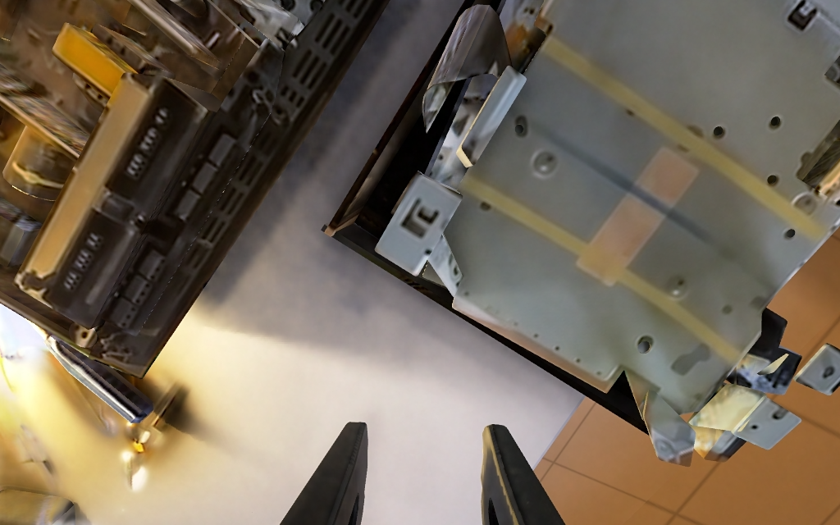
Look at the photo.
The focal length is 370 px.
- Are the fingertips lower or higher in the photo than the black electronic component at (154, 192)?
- lower
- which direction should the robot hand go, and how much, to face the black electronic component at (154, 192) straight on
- 3.8 inches to the left, 1.7 inches up
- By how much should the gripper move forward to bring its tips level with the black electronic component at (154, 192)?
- 2.5 inches
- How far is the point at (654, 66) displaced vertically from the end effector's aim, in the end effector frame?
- 3.2 inches up
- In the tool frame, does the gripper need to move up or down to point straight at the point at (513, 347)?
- down
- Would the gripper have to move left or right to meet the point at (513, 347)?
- right
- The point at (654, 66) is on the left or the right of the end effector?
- right
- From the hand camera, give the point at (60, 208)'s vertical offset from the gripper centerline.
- 1.5 inches up
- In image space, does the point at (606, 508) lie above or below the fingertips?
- below
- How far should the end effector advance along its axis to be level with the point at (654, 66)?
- 3.3 inches
